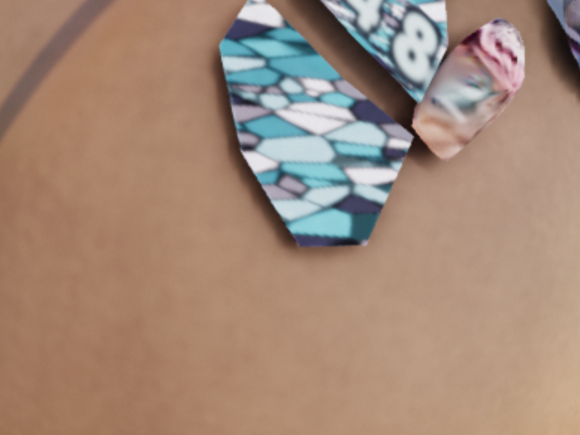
Input: Estimate the distance that separates the mosaic patterned slab @ <320, 141> and the surface at <278, 154>. (in centimeters)
Output: around 2.3 cm
Input: Tell me the distance from the viewpoint to the mosaic patterned slab @ <320, 141>. (in centimeters)
Output: around 19.6 cm
Input: depth from camera for the surface at <302, 147>
(in centimeters)
Output: around 19.5 cm
Input: How much distance lies between the surface at <507, 54> and the surface at <355, 124>, point to point? (in centimeters)
Output: around 11.1 cm
Input: Work out how far the surface at <278, 154> is from the camera's viewpoint. (in centimeters)
Output: around 19.4 cm
